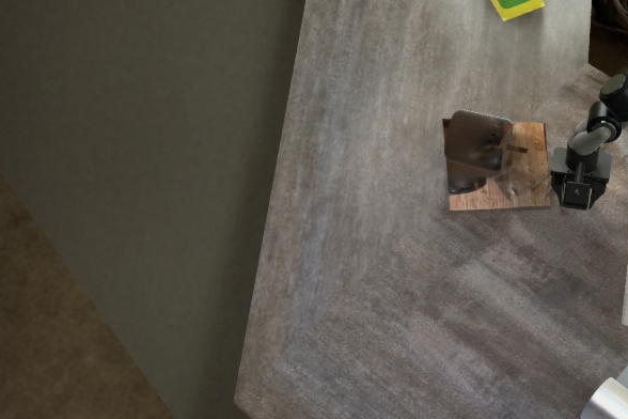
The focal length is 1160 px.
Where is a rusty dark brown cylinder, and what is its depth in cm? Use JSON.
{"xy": [488, 151], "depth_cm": 209.8}
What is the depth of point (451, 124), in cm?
211.5
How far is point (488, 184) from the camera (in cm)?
216.0
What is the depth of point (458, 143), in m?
2.11
